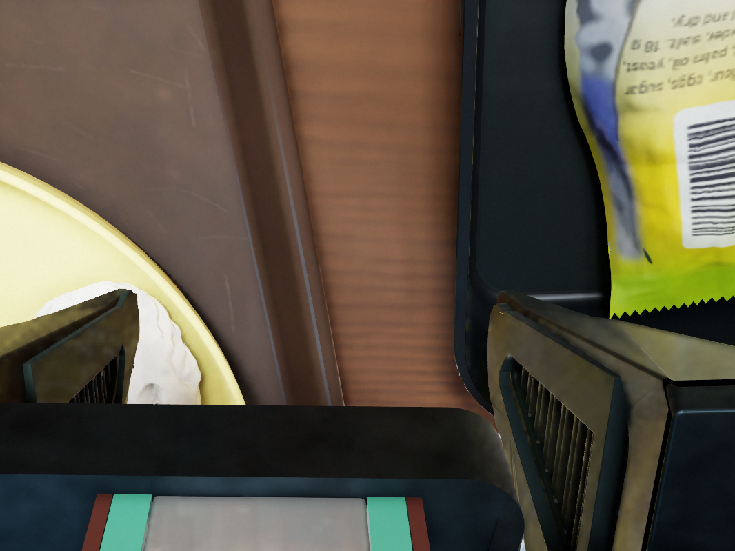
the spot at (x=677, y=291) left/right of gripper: right
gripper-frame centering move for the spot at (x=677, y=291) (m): right: 0.085, down: 0.018
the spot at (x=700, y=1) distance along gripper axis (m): 0.038
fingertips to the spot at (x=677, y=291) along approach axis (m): 0.047
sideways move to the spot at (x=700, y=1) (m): right: 0.075
